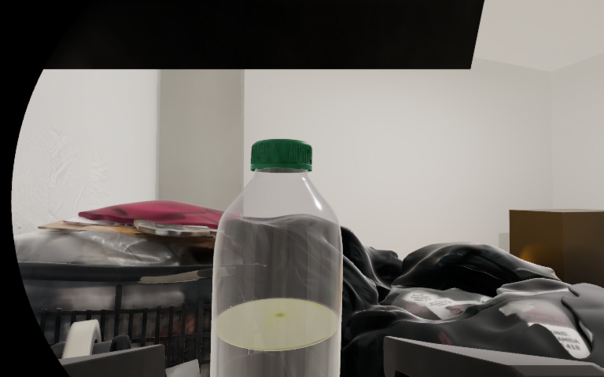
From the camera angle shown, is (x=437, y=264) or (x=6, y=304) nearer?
(x=6, y=304)

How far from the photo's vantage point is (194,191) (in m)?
1.663

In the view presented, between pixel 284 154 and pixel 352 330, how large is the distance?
0.225 m

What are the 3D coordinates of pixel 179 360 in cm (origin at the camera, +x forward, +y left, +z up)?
(34.7, 14.1, -19.9)

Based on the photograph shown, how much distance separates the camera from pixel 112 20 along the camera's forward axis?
1.8 cm

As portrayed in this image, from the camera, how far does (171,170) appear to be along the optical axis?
1.628 m

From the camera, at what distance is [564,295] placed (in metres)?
0.328

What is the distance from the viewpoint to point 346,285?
15.11 inches

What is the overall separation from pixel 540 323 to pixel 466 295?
15.9 centimetres

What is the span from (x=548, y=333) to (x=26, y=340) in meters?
0.359

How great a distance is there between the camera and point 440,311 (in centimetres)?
38.9

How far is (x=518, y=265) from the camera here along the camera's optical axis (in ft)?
1.551

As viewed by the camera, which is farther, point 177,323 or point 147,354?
point 177,323

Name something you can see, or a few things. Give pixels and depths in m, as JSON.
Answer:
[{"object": "maroon cloth", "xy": [178, 210], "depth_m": 0.460}, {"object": "dark grey plastic basket", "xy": [191, 367], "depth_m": 0.327}, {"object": "clear bottle", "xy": [296, 225], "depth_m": 0.171}]

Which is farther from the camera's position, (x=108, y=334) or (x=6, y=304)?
(x=108, y=334)

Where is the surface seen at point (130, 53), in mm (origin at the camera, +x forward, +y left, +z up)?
(19, 11, 8)

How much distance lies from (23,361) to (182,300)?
40.2cm

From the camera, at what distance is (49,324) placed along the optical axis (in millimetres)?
331
